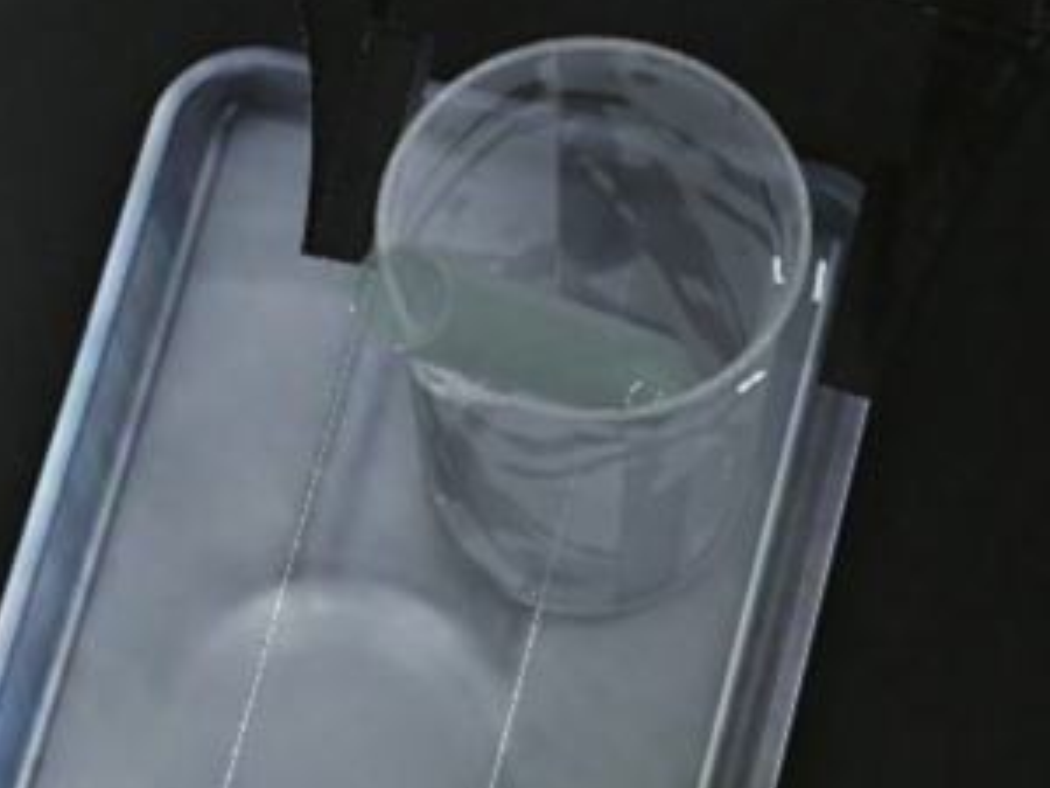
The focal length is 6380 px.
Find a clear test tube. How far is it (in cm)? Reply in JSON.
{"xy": [383, 299], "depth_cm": 109.3}
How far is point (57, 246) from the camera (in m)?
1.270
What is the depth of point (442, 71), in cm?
128.5
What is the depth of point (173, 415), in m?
1.249
